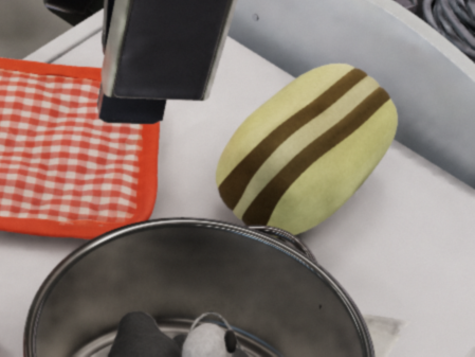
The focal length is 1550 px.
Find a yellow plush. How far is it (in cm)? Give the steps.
Pixel: (331, 140)
Edges: (238, 218), (375, 81)
Size in pixels = √((375 − 238)² + (218 − 81)²) = 194 px
Actual size ≈ 8.4 cm
Distance from the camera = focal length × actual size / size in pixels = 1550 × 8.4 / 194 = 67.1 cm
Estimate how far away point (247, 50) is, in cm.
74.7
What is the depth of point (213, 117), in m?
0.709
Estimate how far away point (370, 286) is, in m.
0.641
